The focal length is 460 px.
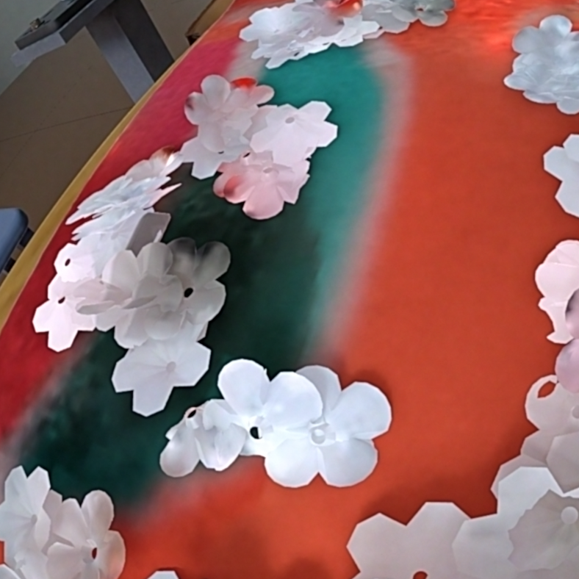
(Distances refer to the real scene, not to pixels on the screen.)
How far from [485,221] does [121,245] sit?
0.261 feet

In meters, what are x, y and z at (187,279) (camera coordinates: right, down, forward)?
(-0.020, -0.002, 0.090)

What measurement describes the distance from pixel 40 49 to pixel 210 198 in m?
0.343

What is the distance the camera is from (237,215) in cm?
10.4

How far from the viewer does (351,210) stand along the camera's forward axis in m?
0.093

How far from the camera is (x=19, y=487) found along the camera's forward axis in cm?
7.8

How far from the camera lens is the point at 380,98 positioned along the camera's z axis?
0.363 ft

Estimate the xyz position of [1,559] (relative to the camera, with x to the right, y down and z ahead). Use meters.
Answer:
(-0.065, 0.060, 0.077)

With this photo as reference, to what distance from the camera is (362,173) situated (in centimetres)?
9.8

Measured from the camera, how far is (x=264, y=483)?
0.228 ft

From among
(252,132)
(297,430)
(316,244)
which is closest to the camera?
(297,430)

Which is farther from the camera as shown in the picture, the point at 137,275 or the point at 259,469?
the point at 137,275

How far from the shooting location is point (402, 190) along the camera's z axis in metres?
0.091

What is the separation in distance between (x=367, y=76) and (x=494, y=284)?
2.97 inches

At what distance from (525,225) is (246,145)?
7.0cm

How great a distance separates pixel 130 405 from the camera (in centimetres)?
8.7

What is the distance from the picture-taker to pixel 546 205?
3.04 inches

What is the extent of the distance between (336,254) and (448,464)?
0.045 meters

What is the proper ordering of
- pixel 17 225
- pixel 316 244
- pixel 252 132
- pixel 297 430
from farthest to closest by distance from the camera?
pixel 17 225 > pixel 252 132 > pixel 316 244 > pixel 297 430

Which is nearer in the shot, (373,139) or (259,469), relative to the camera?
(259,469)

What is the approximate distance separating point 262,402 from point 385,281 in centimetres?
3.1

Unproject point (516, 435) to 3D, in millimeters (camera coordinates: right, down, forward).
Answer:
(33, 22, 60)
